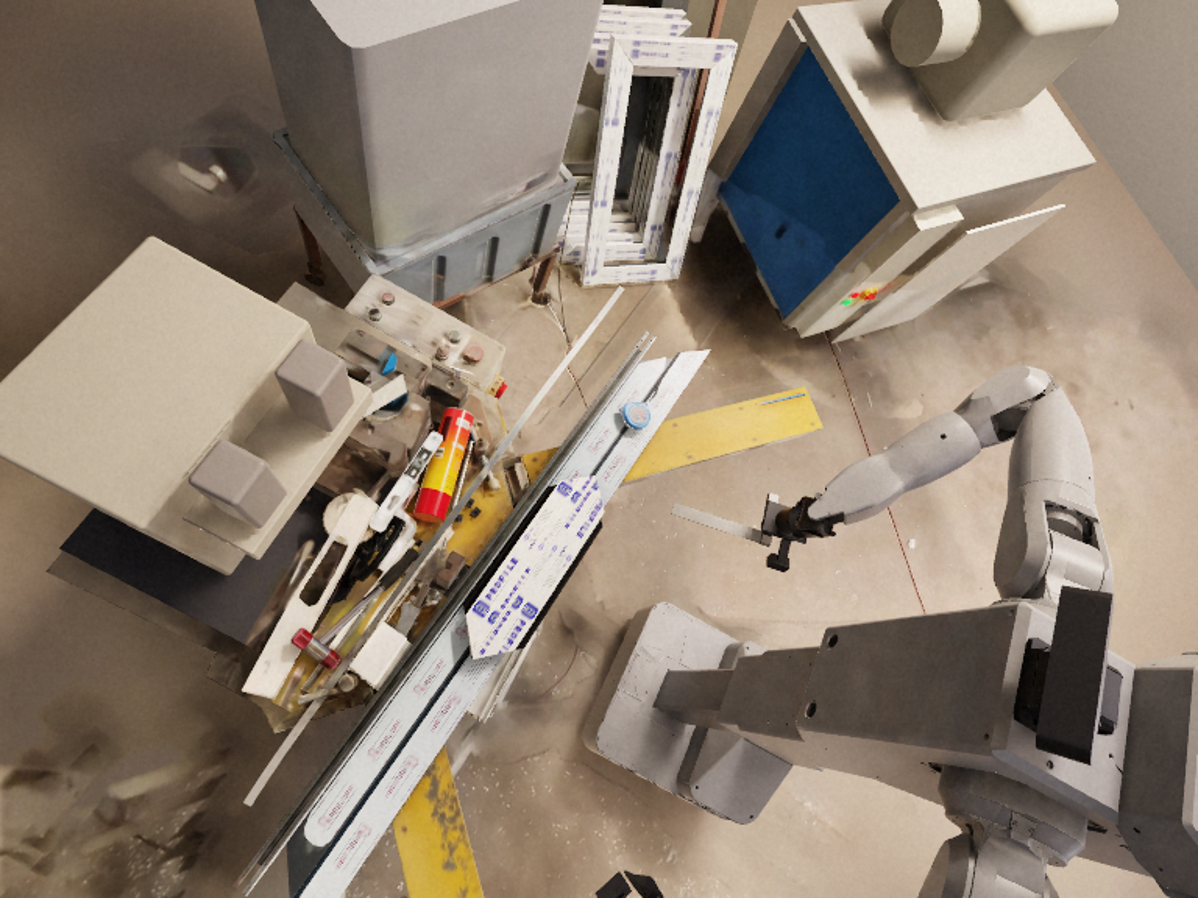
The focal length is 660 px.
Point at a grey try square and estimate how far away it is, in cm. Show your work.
Location: (688, 513)
Edges: (672, 507), (771, 541)
Apparent size = √((771 − 672)² + (541 − 507)²) = 105 px
Real size ≈ 23.8 cm
Distance from the camera = focal length × real size / apparent size = 660 × 23.8 / 105 = 149.6 cm
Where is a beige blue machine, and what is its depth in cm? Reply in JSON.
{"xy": [879, 106], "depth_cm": 202.0}
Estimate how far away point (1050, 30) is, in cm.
178.4
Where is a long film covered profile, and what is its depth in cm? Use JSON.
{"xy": [404, 761], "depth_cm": 118.6}
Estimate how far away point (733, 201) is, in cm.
269.3
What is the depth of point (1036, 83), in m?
2.031
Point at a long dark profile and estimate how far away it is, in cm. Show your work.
Location: (415, 652)
Edges: (259, 864), (653, 336)
Apparent size = √((653 − 259)² + (864 − 336)²) = 659 px
Real size ≈ 126.8 cm
Distance from the camera = focal length × real size / apparent size = 660 × 126.8 / 659 = 127.0 cm
